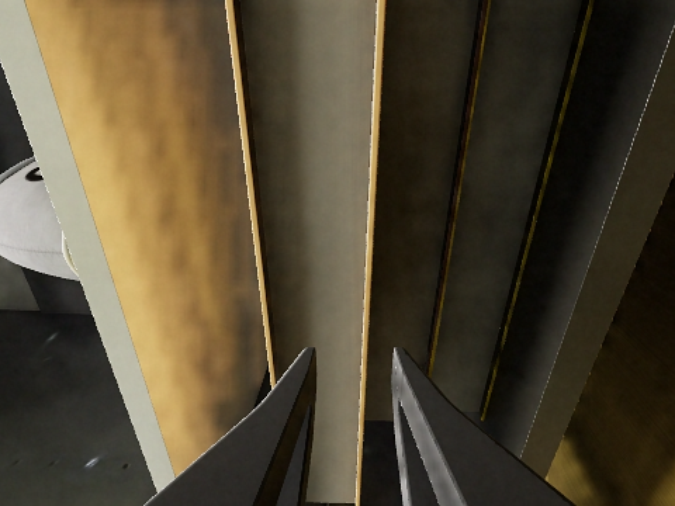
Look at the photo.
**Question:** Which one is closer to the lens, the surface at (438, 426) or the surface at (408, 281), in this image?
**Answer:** surface at (438, 426)

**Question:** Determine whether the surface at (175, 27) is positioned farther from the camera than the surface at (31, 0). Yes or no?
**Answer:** yes

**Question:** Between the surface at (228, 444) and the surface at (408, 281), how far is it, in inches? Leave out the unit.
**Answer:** 5.3

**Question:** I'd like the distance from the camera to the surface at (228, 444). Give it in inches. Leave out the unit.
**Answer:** 2.5

